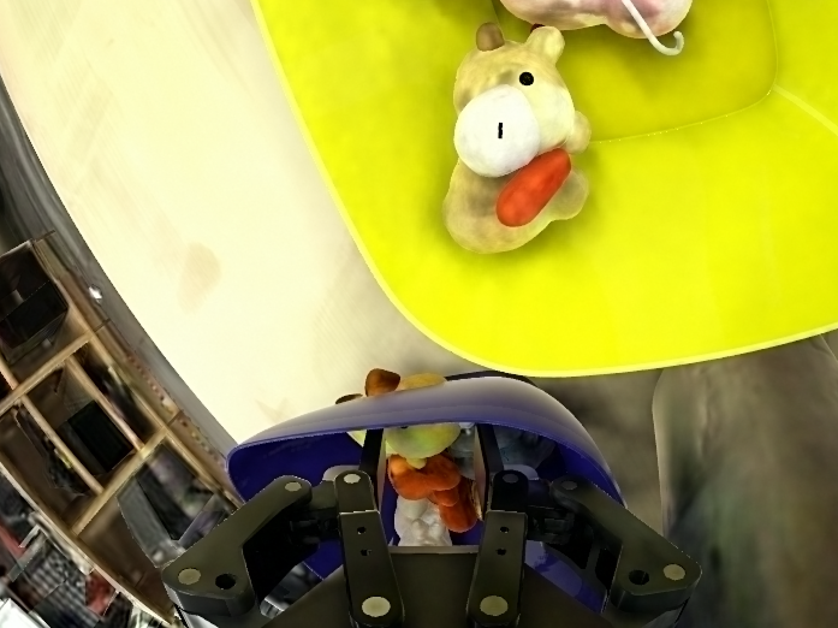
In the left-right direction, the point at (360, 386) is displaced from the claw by four centimetres to the left.
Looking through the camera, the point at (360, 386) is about twenty-seven centimetres away.
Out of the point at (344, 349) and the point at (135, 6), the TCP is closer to the point at (344, 349).
